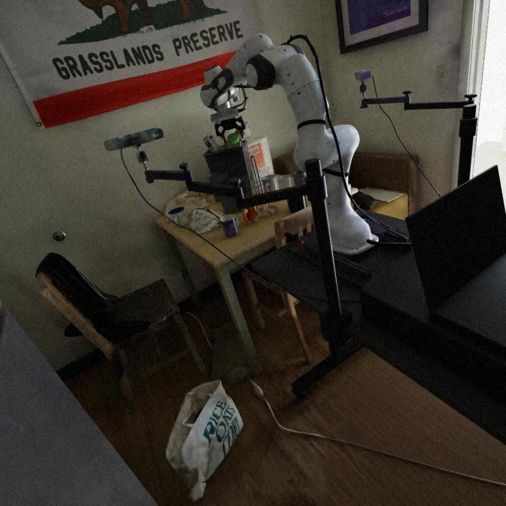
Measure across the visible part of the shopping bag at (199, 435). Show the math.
Actual span ≈ 26.3 cm
Edges: (175, 422), (227, 452)
Span in pixels = √((227 − 175)² + (452 − 422)²) = 60 px
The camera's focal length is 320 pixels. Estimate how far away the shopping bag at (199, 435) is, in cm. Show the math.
Depth = focal length × actual span ÷ span in pixels = 320 × 26.3 ÷ 60 = 140.3 cm
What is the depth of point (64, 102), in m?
1.66
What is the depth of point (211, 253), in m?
1.47
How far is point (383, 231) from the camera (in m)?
1.26
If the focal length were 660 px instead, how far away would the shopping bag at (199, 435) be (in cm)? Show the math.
Depth = focal length × actual span ÷ span in pixels = 660 × 26.3 ÷ 60 = 289.3 cm
